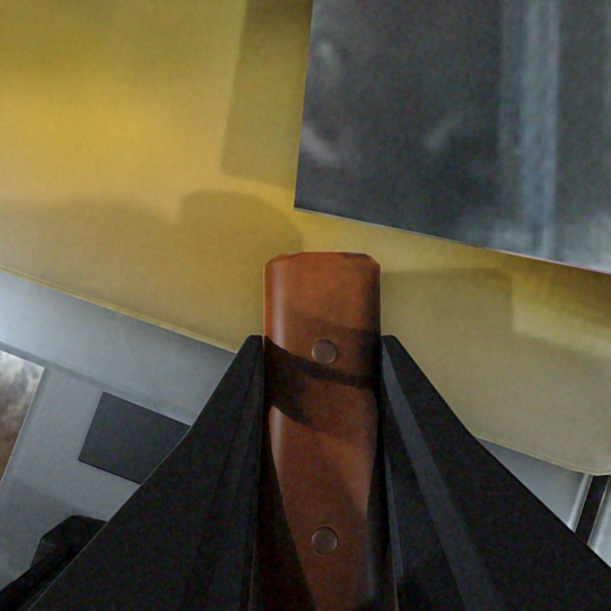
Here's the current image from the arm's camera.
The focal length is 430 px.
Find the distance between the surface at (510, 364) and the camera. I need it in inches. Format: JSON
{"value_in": 4.8}

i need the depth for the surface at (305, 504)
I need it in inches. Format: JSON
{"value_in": 3.4}

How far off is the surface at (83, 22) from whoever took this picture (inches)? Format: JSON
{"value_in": 5.3}

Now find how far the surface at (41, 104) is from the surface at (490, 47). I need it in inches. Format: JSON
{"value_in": 5.2}

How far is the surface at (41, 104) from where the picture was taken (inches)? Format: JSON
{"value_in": 5.3}

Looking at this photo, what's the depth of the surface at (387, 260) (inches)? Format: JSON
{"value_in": 5.0}

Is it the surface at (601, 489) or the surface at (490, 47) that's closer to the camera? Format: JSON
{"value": "surface at (490, 47)"}

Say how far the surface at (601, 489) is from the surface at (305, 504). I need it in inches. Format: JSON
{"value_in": 4.3}

